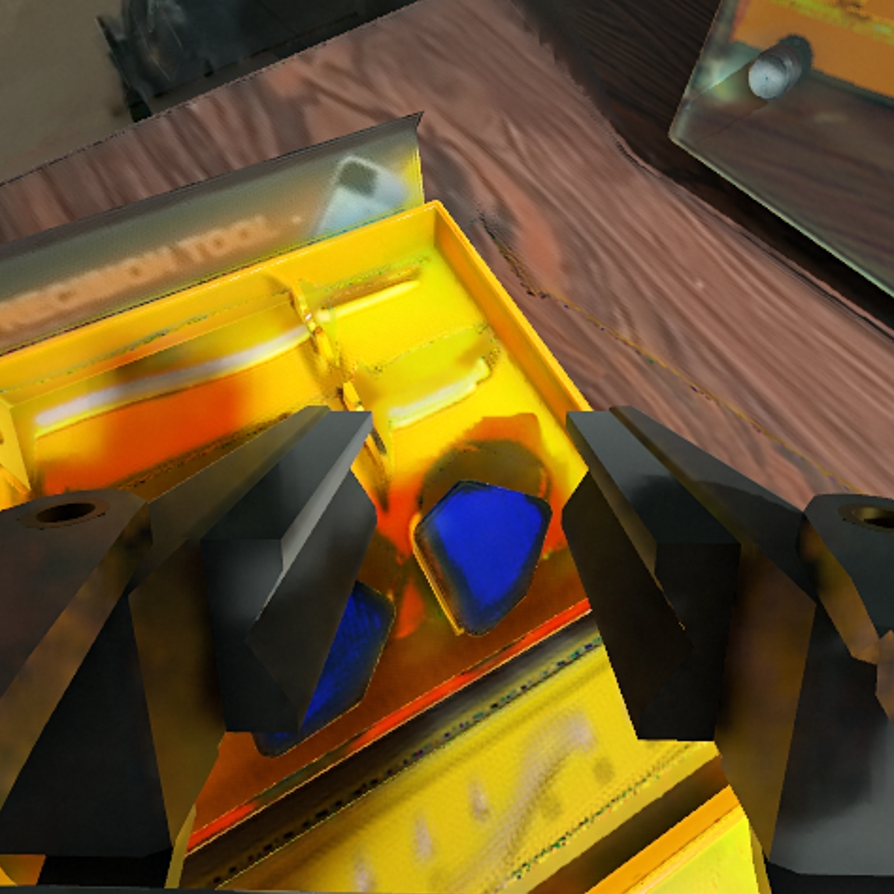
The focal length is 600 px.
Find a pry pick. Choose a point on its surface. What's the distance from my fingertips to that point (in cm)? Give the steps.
Where the fingertips would meet: at (469, 469), depth ≈ 10.9 cm
Pry pick: at (474, 557), depth ≈ 11.6 cm
Forward = object depth - fingertip depth = 11.6 - 10.9 = 0.7 cm
Right of the fingertips ≈ 0.1 cm
Down from the fingertips ≈ 1.7 cm
Straight-line distance = sqrt(forward^2 + right^2 + down^2) = sqrt(0.7^2 + 0.1^2 + 1.7^2) = 1.8 cm
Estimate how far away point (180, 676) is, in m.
0.05
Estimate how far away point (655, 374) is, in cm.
15.6
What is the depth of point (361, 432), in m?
0.10
